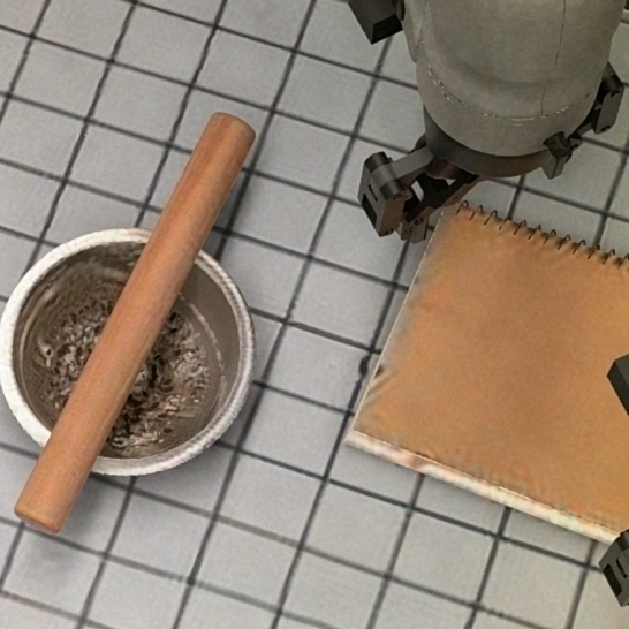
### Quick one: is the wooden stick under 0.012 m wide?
nope

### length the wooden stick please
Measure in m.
0.25

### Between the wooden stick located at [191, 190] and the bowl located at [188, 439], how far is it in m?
0.13

